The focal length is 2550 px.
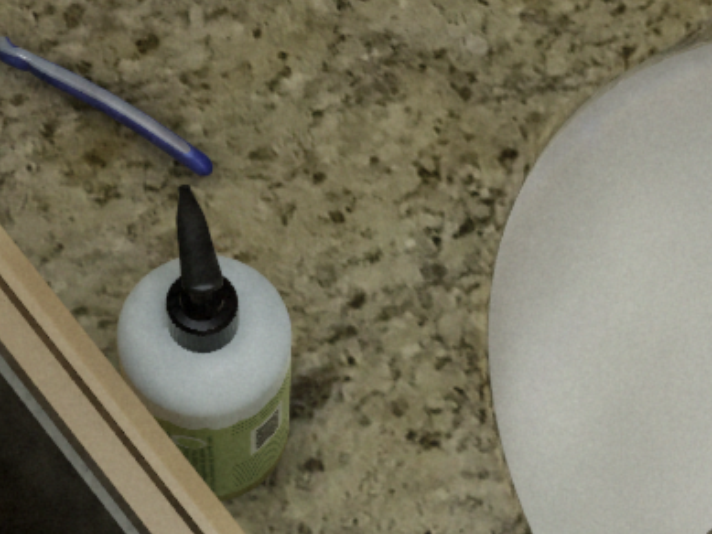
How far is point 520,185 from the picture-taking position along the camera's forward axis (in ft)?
3.694

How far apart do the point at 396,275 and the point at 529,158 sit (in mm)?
83

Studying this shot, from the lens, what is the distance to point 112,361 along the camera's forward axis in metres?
1.087

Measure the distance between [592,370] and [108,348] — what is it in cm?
26.0

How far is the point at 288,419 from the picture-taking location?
1053mm

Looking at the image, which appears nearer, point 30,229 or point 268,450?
point 268,450

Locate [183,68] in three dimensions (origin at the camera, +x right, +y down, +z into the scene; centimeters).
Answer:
(-7.7, -8.9, 113.9)

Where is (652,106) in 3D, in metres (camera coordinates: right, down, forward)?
(0.141, -0.076, 1.210)

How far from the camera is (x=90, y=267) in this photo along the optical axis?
43.40 inches

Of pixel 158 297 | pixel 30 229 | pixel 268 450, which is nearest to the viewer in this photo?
pixel 158 297

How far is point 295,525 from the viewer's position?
41.81 inches

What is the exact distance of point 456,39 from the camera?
1.147 meters

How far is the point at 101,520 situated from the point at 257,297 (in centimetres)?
11.0

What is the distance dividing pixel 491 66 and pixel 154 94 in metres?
0.151

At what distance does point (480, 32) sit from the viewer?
114.9 centimetres

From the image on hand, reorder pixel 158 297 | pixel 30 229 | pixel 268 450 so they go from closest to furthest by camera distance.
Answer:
pixel 158 297, pixel 268 450, pixel 30 229

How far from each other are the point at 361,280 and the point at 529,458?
162 millimetres

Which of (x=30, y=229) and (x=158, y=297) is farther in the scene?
(x=30, y=229)

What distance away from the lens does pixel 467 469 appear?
3.520 ft

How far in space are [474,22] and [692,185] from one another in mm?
154

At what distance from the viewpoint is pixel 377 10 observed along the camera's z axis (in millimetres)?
1152

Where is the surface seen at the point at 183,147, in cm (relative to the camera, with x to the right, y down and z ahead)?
(-7.5, -5.2, 111.2)
